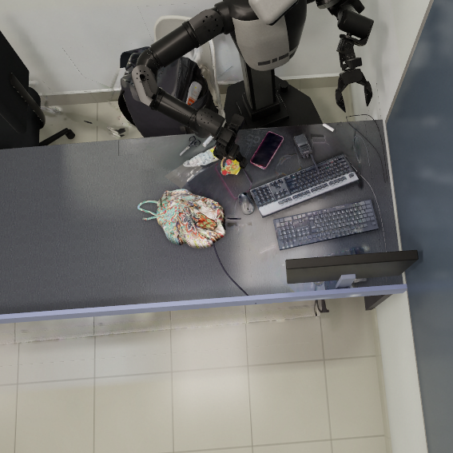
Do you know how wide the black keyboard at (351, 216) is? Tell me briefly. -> Around 0.14 m, I'd say.
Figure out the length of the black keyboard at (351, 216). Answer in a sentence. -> It comes to about 0.44 m.
